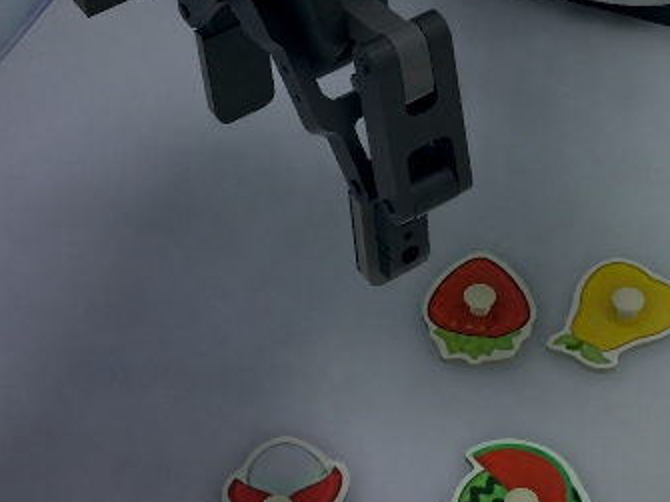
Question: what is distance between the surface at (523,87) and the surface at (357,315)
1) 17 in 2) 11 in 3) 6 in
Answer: 3) 6 in

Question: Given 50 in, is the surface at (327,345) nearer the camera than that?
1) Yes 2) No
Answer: 1) Yes

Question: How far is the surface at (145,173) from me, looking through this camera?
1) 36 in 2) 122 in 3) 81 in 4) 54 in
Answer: 1) 36 in

